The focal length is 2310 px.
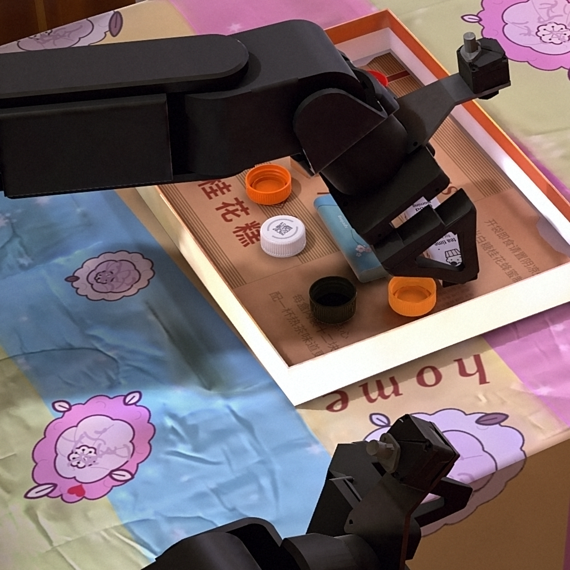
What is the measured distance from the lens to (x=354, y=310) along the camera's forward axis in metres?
1.479

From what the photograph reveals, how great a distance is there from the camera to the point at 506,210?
1550 mm

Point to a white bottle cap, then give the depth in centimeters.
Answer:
[286,235], 152.3 centimeters

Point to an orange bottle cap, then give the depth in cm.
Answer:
[264,177], 158.2 cm

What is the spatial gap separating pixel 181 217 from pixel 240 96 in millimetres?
235

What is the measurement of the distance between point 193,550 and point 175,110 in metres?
0.349

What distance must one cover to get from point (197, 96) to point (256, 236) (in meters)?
0.222

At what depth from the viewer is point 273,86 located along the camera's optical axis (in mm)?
1344

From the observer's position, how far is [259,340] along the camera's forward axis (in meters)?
1.436

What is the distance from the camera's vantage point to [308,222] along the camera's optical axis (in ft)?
5.089

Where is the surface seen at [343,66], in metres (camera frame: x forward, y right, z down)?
(1.365, 0.035, -0.129)

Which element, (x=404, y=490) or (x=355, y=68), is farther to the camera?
(x=355, y=68)

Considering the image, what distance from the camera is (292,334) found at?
4.827 feet

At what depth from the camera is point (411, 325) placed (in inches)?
56.16

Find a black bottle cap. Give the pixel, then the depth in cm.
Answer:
[330, 309], 146.6 cm

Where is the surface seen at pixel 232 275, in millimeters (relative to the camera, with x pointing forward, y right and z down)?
(1515, -34, -6)

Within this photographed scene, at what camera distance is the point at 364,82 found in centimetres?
140.8

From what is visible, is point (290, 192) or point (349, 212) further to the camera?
point (290, 192)

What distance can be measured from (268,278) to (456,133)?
0.194m
